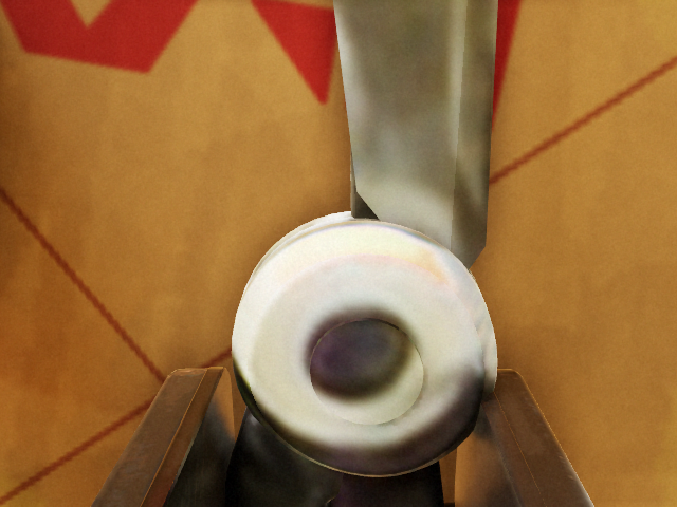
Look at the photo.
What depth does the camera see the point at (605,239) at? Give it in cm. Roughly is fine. 9 cm
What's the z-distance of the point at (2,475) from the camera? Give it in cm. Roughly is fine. 10 cm
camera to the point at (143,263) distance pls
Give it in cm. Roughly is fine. 9 cm
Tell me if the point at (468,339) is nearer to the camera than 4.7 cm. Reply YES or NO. NO
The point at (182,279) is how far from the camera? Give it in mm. 91 mm
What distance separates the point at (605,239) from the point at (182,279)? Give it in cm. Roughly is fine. 6 cm
